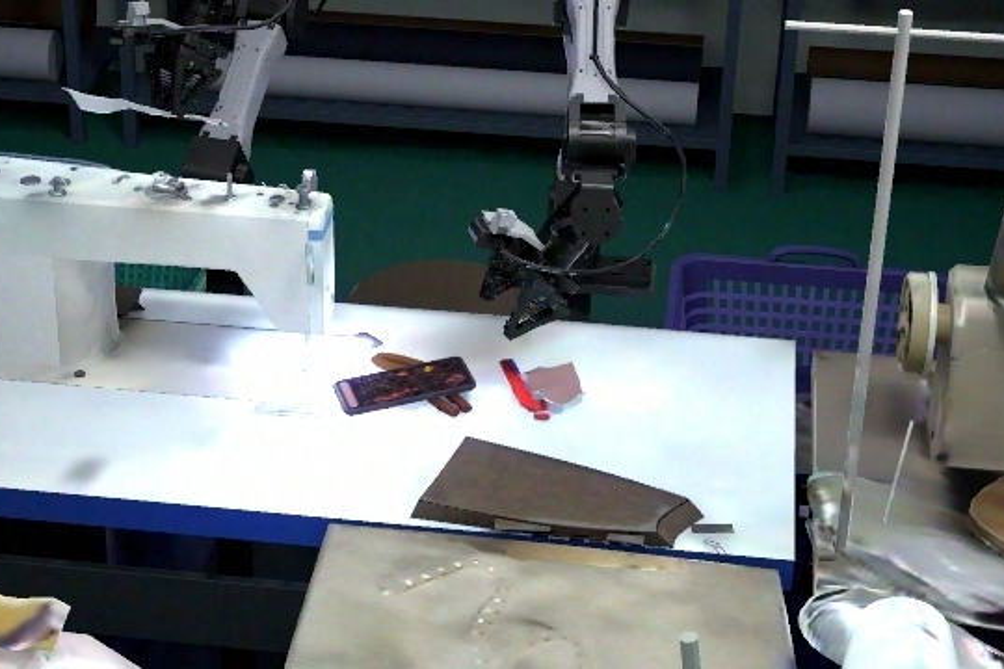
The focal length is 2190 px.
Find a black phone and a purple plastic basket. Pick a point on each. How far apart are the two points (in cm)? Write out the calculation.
Black phone: at (370, 400), depth ~ 261.0 cm
Purple plastic basket: at (681, 307), depth ~ 329.4 cm
Gap across the image ~ 45.8 cm
Depth gap = 329.4 - 261.0 = 68.4 cm
Distance = sqrt(gap across the image**2 + depth gap**2) = sqrt(45.8**2 + 68.4**2) = 82.3 cm
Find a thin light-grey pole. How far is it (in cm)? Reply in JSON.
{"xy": [876, 240], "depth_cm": 217.2}
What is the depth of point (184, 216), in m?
2.57
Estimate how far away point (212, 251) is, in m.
2.59
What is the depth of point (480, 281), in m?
3.54
